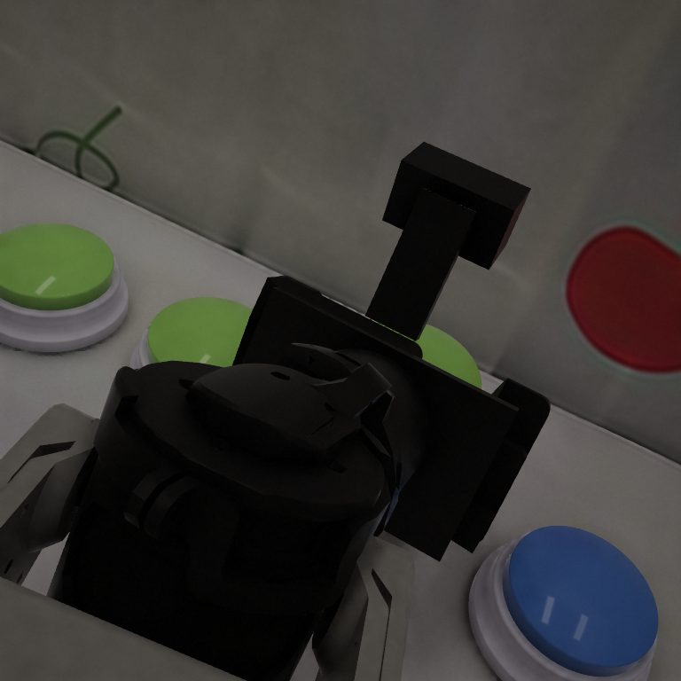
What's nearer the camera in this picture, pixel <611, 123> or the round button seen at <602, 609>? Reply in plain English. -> The round button seen at <602, 609> is closer.
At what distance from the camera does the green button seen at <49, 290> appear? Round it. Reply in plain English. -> Maybe 0.42 meters.
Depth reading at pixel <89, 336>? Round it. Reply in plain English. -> The camera is 0.44 meters from pixel <89, 336>.
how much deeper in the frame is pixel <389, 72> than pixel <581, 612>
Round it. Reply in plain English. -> Pixel <389, 72> is farther by 0.09 meters.
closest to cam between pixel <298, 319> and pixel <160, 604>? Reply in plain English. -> pixel <160, 604>
